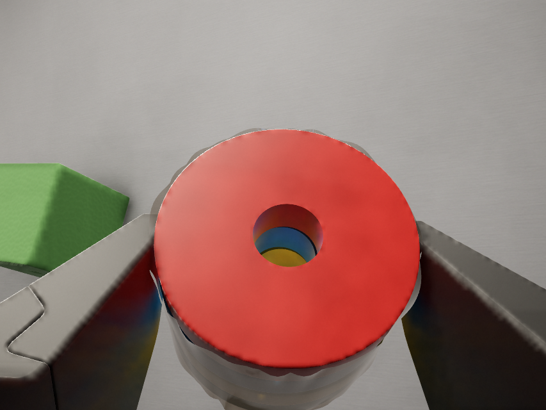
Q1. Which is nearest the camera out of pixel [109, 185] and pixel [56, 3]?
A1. pixel [109, 185]

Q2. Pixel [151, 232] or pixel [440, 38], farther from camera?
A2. pixel [440, 38]

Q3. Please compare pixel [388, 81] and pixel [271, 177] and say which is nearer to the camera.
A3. pixel [271, 177]

